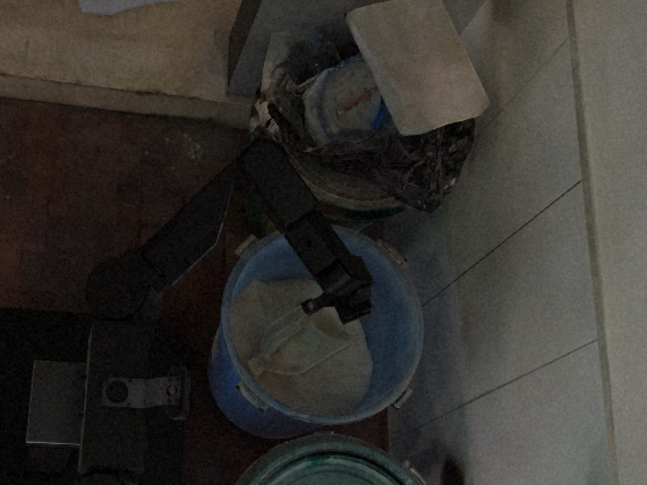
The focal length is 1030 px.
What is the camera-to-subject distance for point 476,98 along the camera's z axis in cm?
225.6

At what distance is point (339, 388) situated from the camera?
2.547 m

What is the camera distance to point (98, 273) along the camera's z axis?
6.309 feet

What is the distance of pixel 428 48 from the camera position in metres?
2.268

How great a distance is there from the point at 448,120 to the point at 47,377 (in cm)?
98.4

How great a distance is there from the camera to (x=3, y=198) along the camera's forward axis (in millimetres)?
2725

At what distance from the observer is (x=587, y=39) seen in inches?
76.66

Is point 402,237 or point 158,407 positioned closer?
point 158,407

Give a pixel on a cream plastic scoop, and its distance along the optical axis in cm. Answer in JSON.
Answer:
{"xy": [294, 331], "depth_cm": 247.3}

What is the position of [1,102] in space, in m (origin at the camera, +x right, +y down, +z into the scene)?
(-0.881, -0.383, 2.814)

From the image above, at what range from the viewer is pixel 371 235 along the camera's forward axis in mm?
2981

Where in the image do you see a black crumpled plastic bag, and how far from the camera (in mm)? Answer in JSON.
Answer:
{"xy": [297, 109], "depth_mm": 2413}

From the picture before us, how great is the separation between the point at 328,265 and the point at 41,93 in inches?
46.92

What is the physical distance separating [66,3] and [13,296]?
0.809m

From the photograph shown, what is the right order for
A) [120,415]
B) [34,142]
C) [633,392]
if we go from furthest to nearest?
[34,142]
[120,415]
[633,392]

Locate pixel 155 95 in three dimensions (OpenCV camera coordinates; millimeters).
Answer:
(-456, -399, 2796)

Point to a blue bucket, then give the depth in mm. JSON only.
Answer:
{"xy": [250, 409], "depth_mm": 2425}

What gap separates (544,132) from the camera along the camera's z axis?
2049 mm

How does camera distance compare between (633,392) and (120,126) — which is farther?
(120,126)

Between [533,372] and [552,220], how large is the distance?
29.7 cm
